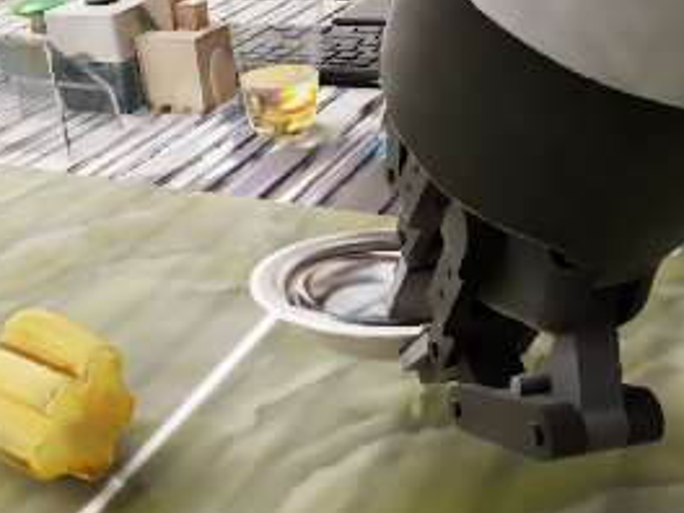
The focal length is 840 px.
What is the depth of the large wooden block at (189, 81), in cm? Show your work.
True size ≈ 6.4 cm
Edges: (181, 31), (196, 116)
Apparent size = √((196 - 181)² + (116 - 31)²) = 86 px
Distance = focal length · true size / apparent size = 840 · 6.4 / 86 = 62.5 cm
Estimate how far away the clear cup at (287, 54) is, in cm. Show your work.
True size ≈ 6.1 cm
Edges: (233, 54), (320, 54)
Apparent size = 320 - 233 = 87 px
Distance = focal length · true size / apparent size = 840 · 6.1 / 87 = 58.9 cm
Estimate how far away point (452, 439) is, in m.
0.32
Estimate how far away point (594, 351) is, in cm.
16.8
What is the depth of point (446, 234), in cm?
18.7
